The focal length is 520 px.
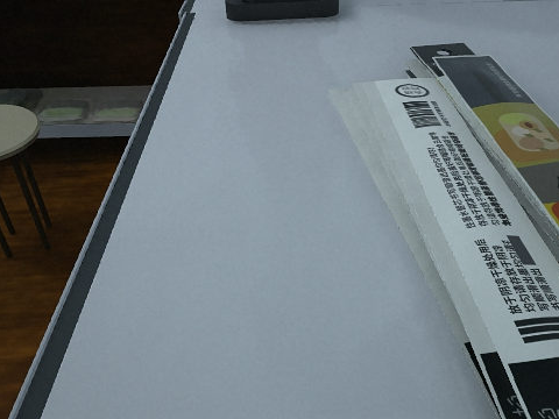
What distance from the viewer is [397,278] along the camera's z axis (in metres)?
0.146

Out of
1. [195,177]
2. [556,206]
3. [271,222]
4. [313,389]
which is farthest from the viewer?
[195,177]

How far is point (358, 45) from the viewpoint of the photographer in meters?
0.279

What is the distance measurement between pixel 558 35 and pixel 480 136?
14.3 centimetres

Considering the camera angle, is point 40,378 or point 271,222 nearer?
point 40,378

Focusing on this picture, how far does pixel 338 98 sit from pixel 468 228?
0.103m

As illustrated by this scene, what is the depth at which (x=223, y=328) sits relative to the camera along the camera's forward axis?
135 millimetres

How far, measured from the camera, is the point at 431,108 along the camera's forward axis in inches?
7.84

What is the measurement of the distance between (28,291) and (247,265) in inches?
65.90

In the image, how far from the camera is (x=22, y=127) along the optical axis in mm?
1485

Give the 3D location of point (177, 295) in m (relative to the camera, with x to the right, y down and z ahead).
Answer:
(-0.028, 0.024, 0.145)

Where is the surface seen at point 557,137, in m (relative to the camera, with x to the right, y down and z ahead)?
(0.093, -0.024, 0.173)

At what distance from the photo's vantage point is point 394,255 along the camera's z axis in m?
0.154

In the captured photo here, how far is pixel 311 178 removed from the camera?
18.5 centimetres

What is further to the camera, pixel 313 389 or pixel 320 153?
pixel 320 153

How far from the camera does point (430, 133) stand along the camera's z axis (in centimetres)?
18.5

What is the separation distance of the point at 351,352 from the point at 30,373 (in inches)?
3.08
